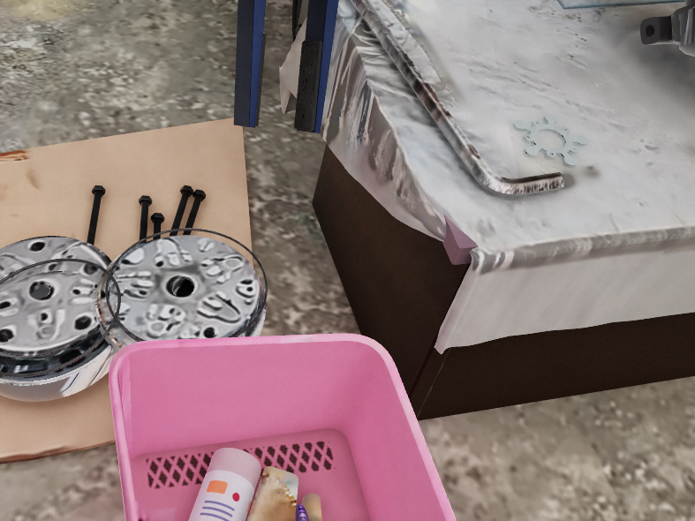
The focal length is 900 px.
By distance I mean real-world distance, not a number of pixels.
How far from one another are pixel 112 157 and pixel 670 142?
52.6cm

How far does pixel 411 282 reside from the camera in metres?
0.704

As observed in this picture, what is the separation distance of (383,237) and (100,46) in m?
0.476

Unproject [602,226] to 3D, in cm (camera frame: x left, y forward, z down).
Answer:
(-17.0, 61.0, -2.3)

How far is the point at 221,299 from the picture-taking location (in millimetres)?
718

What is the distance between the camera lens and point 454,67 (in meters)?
0.700

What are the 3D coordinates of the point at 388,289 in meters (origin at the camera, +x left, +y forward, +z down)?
(-0.034, 0.749, 0.024)

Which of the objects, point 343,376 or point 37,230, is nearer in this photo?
point 343,376

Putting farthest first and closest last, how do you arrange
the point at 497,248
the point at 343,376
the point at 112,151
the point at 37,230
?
the point at 112,151, the point at 37,230, the point at 343,376, the point at 497,248

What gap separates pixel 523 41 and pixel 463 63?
0.070 m

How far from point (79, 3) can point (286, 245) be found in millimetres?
440

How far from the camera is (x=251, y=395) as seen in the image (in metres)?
0.686

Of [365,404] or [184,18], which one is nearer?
[365,404]

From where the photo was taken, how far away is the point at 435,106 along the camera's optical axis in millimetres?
643

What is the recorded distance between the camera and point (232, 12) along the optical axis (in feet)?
3.675

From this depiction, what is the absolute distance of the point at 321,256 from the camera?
876mm

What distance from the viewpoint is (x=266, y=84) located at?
40.87 inches
